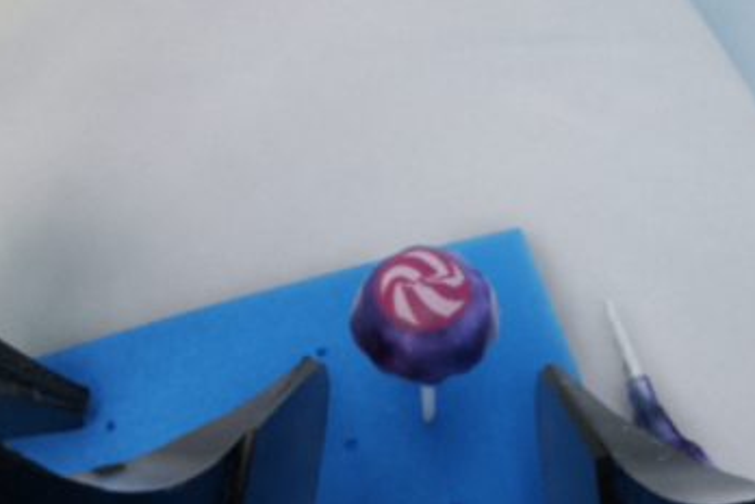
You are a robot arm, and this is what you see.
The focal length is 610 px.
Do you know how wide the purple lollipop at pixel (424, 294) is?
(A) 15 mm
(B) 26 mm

B

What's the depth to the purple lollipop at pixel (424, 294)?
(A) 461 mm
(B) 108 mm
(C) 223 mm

B

